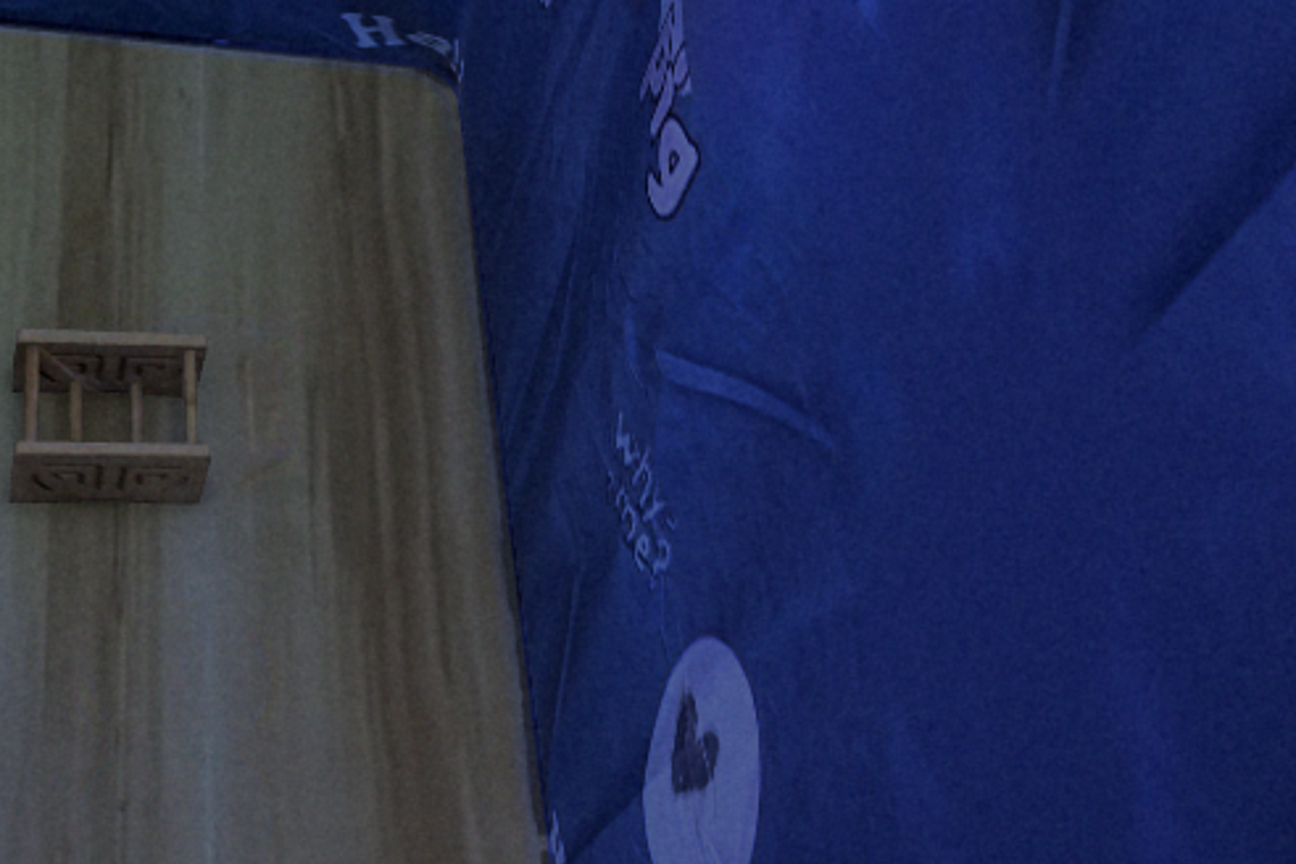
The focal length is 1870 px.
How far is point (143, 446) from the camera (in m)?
1.044
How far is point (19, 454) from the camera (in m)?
1.023
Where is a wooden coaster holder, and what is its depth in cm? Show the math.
Position in the image: (38, 462)
Edges: (24, 416), (197, 416)
Span in pixels = 197 - 24 = 173 px
Actual span ≈ 9.6 cm
Depth = focal length × actual span / span in pixels = 1870 × 9.6 / 173 = 103.8 cm
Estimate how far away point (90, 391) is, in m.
1.116
